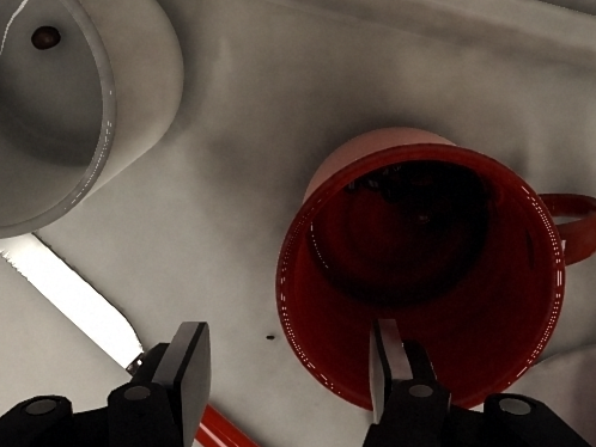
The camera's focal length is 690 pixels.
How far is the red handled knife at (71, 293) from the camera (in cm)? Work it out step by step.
Physical size ≈ 1.7 cm
Edges: (58, 308), (85, 279)
Size in pixels = √((85 − 58)² + (308 − 279)²) = 40 px
Distance from the camera = focal length × physical size / size in pixels = 690 × 1.7 / 40 = 29.3 cm
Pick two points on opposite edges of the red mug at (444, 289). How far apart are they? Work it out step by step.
Physical size ≈ 9.1 cm
Edges: (288, 227), (552, 332)
Size in pixels = √((552 − 288)² + (332 − 227)²) = 284 px
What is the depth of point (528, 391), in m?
0.309
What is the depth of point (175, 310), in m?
0.304
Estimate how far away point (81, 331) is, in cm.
30.8
